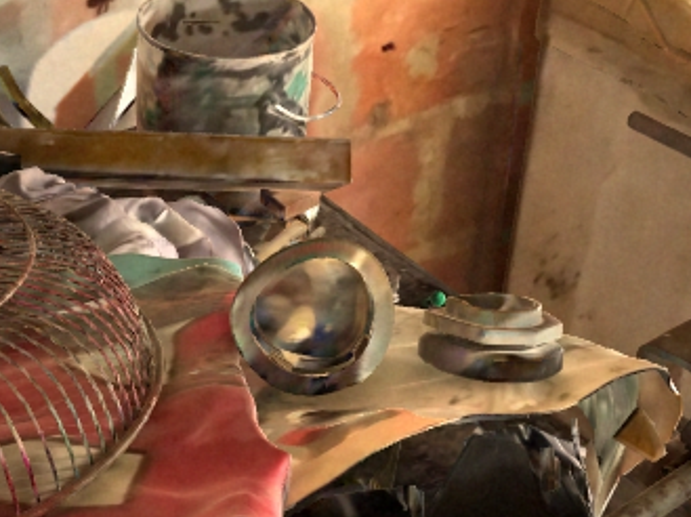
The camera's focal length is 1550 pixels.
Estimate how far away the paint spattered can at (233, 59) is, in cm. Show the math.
Actual size ≈ 15.4 cm
Edges: (137, 57), (312, 61)
Apparent size = √((312 - 137)² + (61 - 57)²) = 175 px
Depth = focal length · actual size / apparent size = 1550 · 15.4 / 175 = 136.4 cm
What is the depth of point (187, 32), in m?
1.446
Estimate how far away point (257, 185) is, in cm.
128.8
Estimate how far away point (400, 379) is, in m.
0.810
